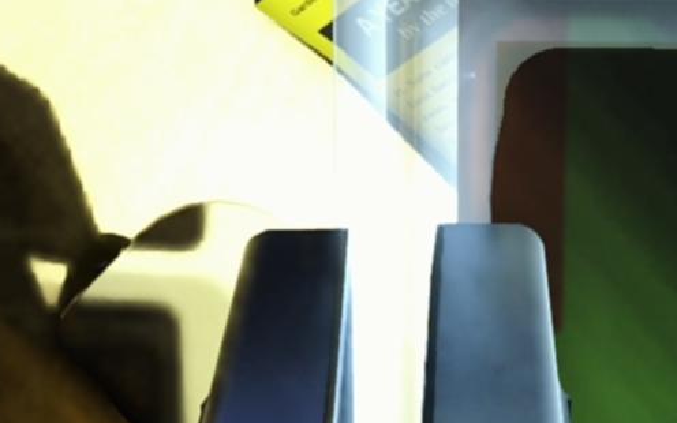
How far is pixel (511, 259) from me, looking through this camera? 9.3 cm.
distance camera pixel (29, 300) 23.5 cm.
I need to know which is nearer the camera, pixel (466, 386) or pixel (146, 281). Pixel (466, 386).
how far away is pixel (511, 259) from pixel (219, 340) 14.8 cm.
